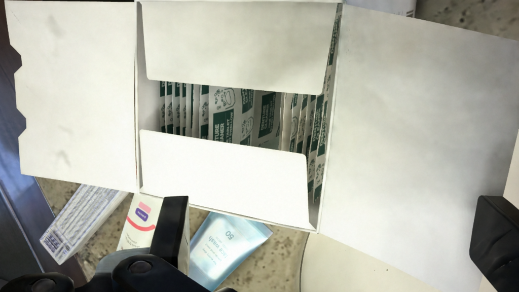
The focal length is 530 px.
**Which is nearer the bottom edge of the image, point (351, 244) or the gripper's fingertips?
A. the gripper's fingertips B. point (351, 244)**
B

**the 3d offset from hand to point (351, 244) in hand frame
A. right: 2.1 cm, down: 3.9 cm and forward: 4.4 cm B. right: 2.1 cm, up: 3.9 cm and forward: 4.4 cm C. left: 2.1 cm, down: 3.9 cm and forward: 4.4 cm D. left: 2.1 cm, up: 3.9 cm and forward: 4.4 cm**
A

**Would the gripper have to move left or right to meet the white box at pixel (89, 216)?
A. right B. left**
B

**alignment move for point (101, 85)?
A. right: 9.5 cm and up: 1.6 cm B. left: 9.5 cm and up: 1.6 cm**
B

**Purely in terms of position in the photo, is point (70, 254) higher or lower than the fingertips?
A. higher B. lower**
B

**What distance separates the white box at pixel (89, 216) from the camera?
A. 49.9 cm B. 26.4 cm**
A

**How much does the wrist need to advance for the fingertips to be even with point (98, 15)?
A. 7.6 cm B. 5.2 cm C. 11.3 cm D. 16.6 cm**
C

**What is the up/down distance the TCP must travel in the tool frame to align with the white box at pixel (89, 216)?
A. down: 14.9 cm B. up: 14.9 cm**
A

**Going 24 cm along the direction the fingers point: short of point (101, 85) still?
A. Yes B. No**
B

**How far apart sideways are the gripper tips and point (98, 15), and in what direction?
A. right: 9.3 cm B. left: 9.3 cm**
B

